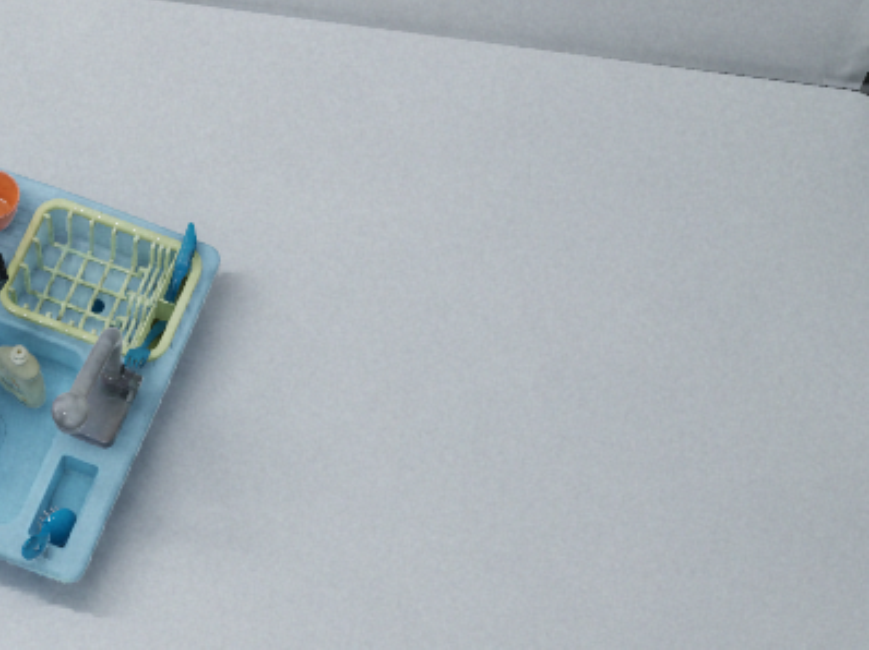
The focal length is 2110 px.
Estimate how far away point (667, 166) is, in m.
2.361
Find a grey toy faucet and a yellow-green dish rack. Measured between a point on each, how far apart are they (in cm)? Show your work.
Grey toy faucet: pixel (110, 382), depth ≈ 204.7 cm
Yellow-green dish rack: pixel (162, 310), depth ≈ 215.8 cm
Gap in the image plane ≈ 8.4 cm
Depth gap = 215.8 - 204.7 = 11.1 cm
Total distance = √(gap in the image plane² + depth gap²) = √(8.4² + 11.1²) = 13.9 cm
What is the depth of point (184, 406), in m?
2.200
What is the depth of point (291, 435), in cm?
219.0
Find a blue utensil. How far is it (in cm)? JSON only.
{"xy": [60, 533], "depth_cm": 202.9}
